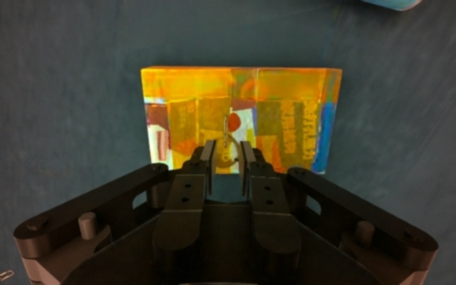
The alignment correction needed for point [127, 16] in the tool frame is 81 millimetres left and 96 millimetres up.
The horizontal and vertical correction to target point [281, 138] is 44 millimetres right and 3 millimetres up.
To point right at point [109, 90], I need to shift 107 millimetres left and 37 millimetres up.
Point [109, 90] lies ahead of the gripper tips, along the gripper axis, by 63 millimetres.
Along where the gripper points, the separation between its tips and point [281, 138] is 32 millimetres.
